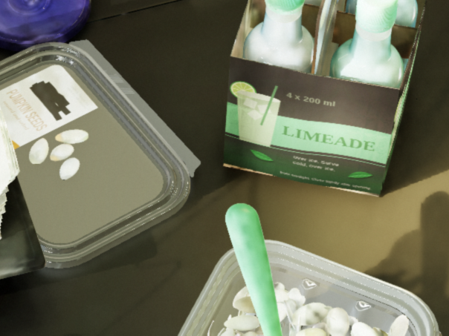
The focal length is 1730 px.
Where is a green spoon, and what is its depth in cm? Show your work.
Location: (252, 251)
Opposite edges: (242, 274), (269, 266)
Span in pixels = √((269 - 242)² + (274 - 266)²) = 28 px
True span ≈ 1.8 cm
Depth = focal length · true span / span in pixels = 1730 · 1.8 / 28 = 111.2 cm
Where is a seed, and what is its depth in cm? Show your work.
Location: (58, 155)
Opposite edges: (50, 157), (72, 146)
Span in pixels = √((72 - 50)² + (157 - 146)²) = 25 px
True span ≈ 1.8 cm
Depth = focal length · true span / span in pixels = 1730 · 1.8 / 25 = 124.6 cm
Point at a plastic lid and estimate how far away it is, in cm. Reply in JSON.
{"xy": [100, 209], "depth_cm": 116.1}
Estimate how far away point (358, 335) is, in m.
1.062
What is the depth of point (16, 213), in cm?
111.2
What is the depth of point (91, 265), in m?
1.137
